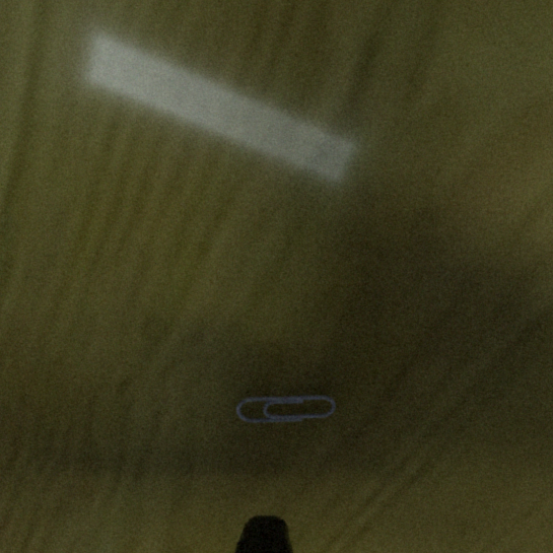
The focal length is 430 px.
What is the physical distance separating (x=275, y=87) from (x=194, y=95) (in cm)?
1.7

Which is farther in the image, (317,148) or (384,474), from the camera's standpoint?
(384,474)

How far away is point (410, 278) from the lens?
109mm

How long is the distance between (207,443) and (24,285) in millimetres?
68

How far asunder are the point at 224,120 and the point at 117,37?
0.026m

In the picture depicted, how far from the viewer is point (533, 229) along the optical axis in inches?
4.10

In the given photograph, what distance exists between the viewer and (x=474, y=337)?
116 millimetres

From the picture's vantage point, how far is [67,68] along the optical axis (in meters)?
0.089

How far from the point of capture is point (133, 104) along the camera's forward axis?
92 mm

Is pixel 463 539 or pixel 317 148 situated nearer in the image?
pixel 317 148

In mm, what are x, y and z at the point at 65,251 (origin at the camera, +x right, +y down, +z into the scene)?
(-52, -6, 105)

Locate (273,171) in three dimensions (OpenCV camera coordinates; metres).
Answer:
(-0.001, -0.024, 0.098)

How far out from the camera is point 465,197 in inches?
3.96

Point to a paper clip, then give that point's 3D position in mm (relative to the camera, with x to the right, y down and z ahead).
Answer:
(291, 398), at (4, 34, 120)

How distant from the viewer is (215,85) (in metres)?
0.091

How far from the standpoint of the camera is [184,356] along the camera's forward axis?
117 millimetres

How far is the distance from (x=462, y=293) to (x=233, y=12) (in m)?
0.083

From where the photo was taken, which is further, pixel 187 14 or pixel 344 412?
pixel 344 412
